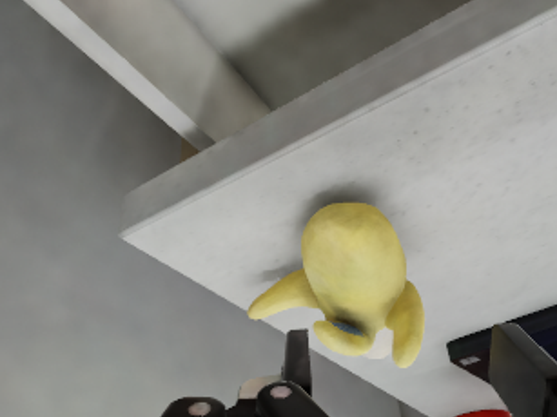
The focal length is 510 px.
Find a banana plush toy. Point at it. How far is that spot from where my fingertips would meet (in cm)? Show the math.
Where the fingertips would meet: at (397, 348), depth ~ 17.1 cm
Banana plush toy: at (358, 276), depth ~ 24.3 cm
Ahead = object depth - fingertip depth = 24.3 - 17.1 = 7.2 cm
Right of the fingertips ~ -0.6 cm
Down from the fingertips ~ -2.4 cm
Total distance = sqrt(ahead**2 + right**2 + down**2) = sqrt(7.2**2 + (-0.6)**2 + (-2.4)**2) = 7.6 cm
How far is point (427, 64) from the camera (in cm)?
20.9
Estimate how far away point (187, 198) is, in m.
0.260
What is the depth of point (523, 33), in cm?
19.4
